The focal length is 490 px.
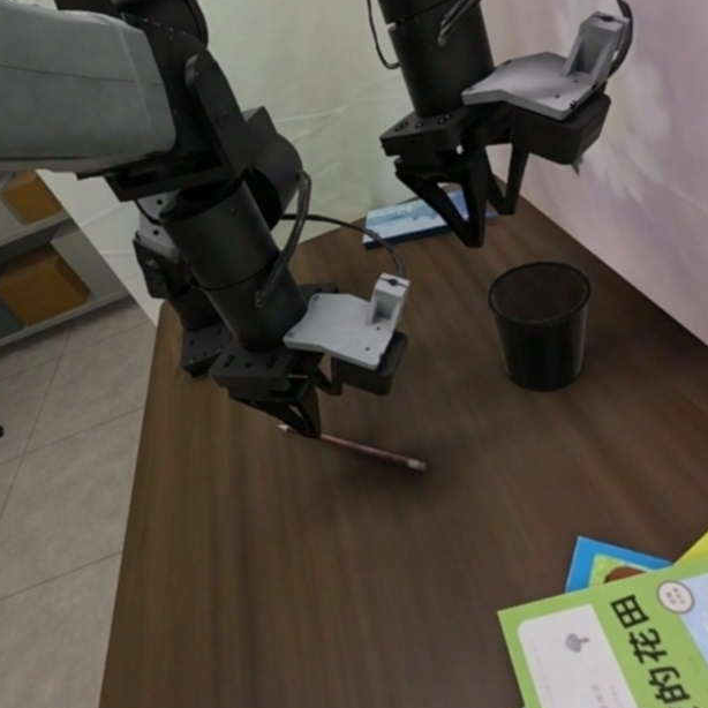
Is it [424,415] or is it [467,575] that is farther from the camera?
[424,415]

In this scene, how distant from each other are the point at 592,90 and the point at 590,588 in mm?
295

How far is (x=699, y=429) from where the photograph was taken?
39.8 centimetres

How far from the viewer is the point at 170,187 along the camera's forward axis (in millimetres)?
284

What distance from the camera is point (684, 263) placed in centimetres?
40.8

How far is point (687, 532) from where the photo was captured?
347mm

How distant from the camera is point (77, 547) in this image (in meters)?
1.516

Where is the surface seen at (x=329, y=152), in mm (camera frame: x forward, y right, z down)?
(747, -36, -303)

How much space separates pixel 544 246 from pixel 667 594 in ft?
1.499

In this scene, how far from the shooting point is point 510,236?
0.674 meters

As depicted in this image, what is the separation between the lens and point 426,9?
287 millimetres

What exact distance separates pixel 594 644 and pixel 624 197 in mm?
379

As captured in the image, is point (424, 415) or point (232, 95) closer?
point (232, 95)

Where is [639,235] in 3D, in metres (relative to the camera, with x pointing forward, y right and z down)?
(0.463, 0.275, -0.114)

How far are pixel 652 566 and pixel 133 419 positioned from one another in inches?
73.32

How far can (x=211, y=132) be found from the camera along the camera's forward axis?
25.7 cm

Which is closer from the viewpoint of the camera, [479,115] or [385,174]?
[479,115]
